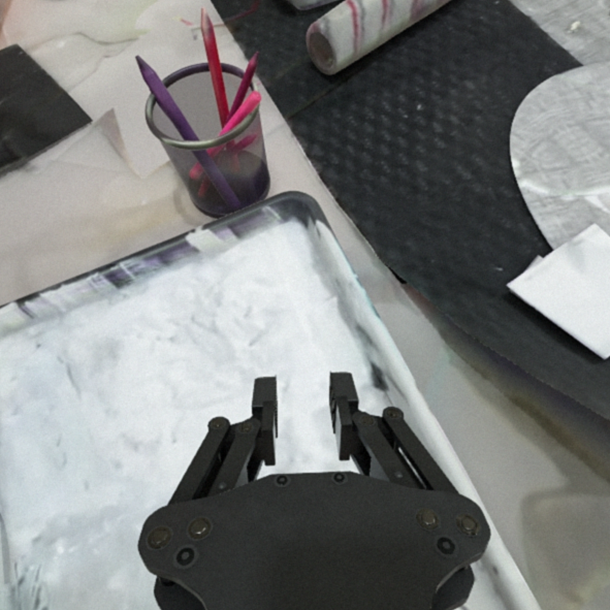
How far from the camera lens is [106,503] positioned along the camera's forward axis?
0.28 m

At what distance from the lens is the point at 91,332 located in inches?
12.99

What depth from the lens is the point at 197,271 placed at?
348mm

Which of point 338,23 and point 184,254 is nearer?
point 184,254

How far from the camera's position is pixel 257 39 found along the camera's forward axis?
0.51 metres

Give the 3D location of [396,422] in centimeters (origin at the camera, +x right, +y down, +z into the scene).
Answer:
(3.1, 4.0, 14.6)

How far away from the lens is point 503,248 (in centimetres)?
37.1

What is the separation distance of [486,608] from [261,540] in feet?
0.66

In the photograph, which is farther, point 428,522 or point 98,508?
point 98,508

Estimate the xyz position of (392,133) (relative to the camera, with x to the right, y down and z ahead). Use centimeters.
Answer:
(8.8, -17.3, 43.3)

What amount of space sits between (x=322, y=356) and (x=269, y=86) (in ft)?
1.08

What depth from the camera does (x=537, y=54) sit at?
46.5 cm

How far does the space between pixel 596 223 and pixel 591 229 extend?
0.02 metres

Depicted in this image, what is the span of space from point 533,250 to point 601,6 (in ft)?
1.13

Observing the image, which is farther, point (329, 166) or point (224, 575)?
point (329, 166)

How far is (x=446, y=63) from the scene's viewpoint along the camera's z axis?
1.540 feet

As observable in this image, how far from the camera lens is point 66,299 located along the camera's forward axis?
33.6 cm
